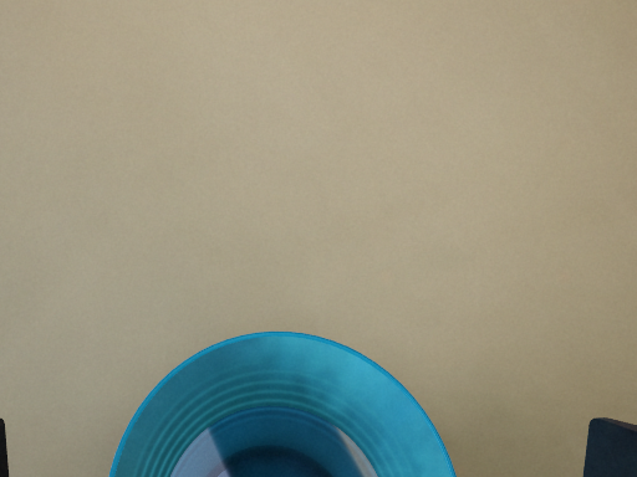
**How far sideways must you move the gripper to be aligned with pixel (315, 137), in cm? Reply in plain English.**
Roughly 2.5 centimeters right.

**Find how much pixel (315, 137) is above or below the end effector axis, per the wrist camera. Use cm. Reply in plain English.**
About 2.9 centimeters up.

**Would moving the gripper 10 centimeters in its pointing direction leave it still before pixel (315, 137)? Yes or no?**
yes

